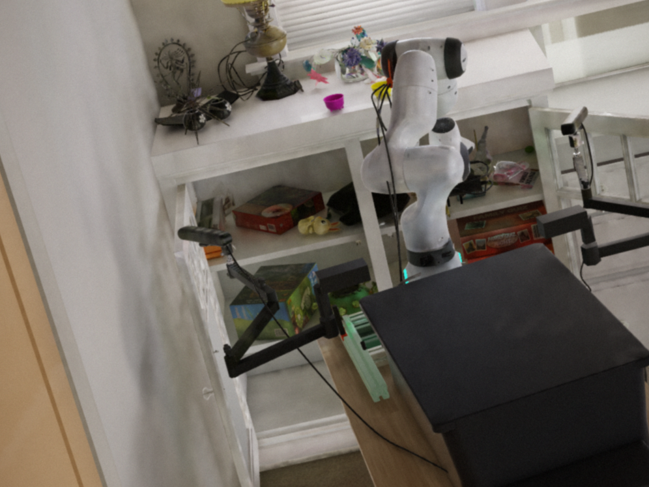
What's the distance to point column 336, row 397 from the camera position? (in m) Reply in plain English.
The distance from the camera to point column 336, row 397 is 4.80 m.
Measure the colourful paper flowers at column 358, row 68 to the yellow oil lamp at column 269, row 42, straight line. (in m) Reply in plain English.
The real-world distance between the colourful paper flowers at column 358, row 68 and the yellow oil lamp at column 269, row 42 is approximately 0.27 m.
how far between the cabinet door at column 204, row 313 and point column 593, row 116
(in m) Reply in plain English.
A string stretched from the cabinet door at column 204, row 313 to point column 593, row 116 would measure 1.18 m.
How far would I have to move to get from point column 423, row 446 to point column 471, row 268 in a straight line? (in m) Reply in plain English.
The Euclidean distance from point column 423, row 446 to point column 471, row 268 measures 0.46 m.
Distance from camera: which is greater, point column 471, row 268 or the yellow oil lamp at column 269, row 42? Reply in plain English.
When point column 471, row 268 and the yellow oil lamp at column 269, row 42 are compared by camera distance, the farther is the yellow oil lamp at column 269, row 42.
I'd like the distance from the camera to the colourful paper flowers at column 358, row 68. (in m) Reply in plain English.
From where the picture was taken, the colourful paper flowers at column 358, row 68 is about 4.49 m away.
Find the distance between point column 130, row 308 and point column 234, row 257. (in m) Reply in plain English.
The 3D distance between point column 130, row 308 and point column 234, row 257 comes to 1.03 m.
